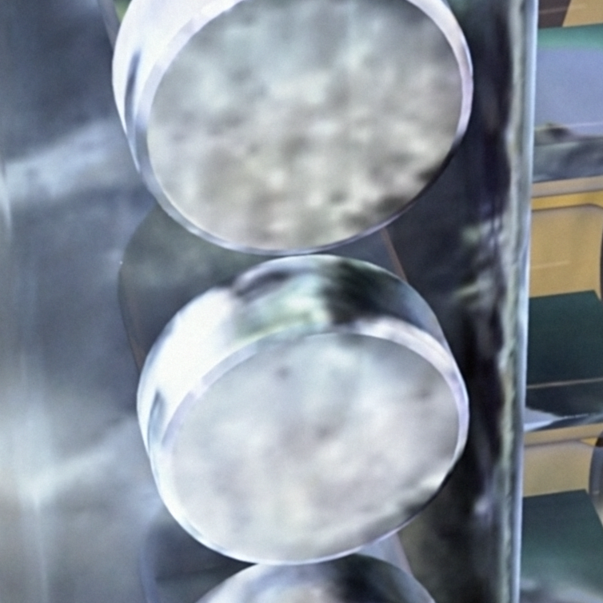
Operator: How far does the camera sit from the spice jar @ <257, 359>? No need to be exact.
Robot: 40 cm.
Operator: From the camera, how far is the spot at pixel <317, 558>? No need to be exact.
Robot: 42 cm.
Operator: how far is the spot at pixel <246, 526> from the spot at pixel <60, 33> in real life
No need to be exact.
Robot: 8 cm.
Operator: Tell me how far into the scene the spot at pixel <219, 152> sits, measured from the camera. No need to be exact.
Robot: 38 cm.
